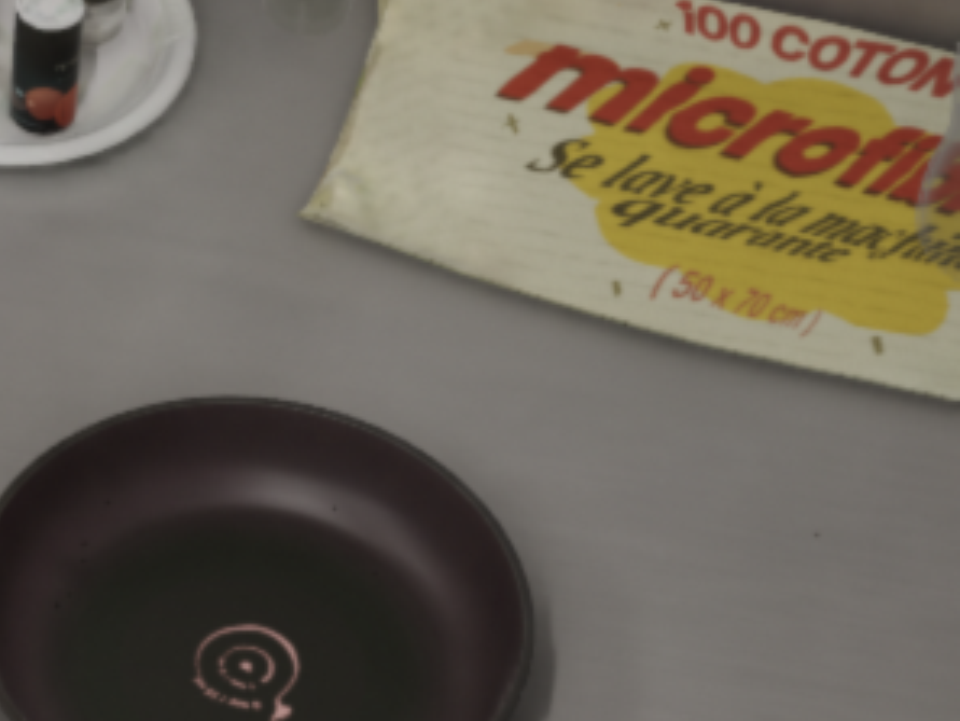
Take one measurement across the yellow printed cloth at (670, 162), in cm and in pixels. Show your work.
Real span ~ 34.0 cm
Opposite edges: (355, 90), (914, 218)
Apparent span = sqrt((914 - 355)**2 + (218 - 90)**2) = 573 px
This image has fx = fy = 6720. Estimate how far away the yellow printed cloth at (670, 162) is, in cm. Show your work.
Depth = focal length * real span / apparent span = 6720 * 34.0 / 573 = 398.7 cm
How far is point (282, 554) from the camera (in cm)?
378.8
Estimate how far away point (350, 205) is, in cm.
396.0
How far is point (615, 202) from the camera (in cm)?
398.6
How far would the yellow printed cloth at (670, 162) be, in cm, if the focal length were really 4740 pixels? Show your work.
Depth = focal length * real span / apparent span = 4740 * 34.0 / 573 = 281.3 cm
